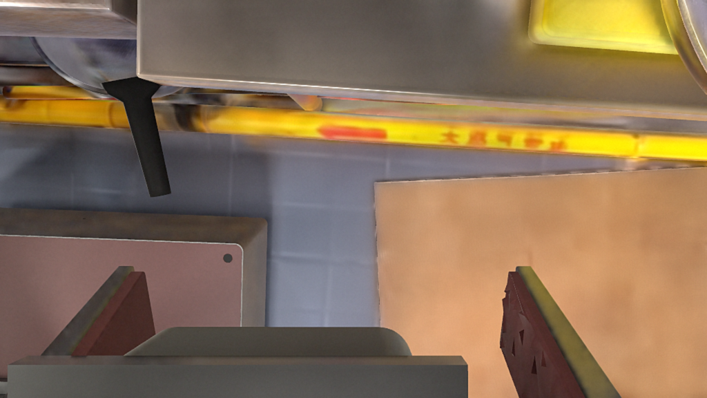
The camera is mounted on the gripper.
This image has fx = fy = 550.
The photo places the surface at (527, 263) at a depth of 1084 millimeters.
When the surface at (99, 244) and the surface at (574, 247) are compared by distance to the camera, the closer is the surface at (99, 244).
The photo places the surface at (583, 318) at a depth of 1098 millimeters.
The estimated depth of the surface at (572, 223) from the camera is 1078 millimeters.
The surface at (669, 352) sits 1111 millimeters from the camera.
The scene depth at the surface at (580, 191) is 1071 millimeters.
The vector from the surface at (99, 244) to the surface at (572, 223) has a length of 840 millimeters.
